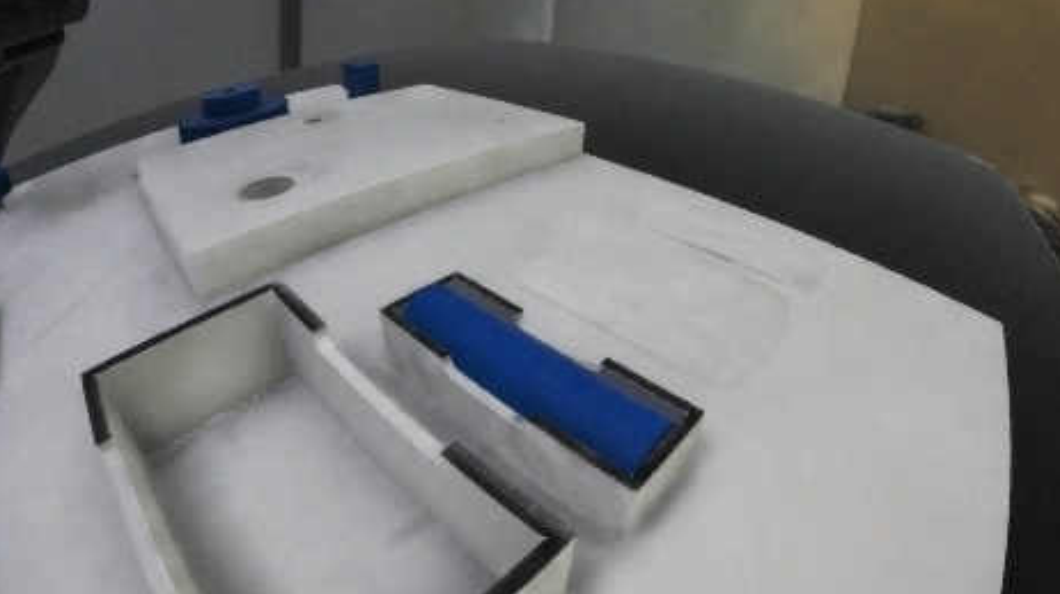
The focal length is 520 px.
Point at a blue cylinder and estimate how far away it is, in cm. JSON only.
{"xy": [629, 420], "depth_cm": 6.9}
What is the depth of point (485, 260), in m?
0.130
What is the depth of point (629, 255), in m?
0.138
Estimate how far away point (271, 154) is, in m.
0.154
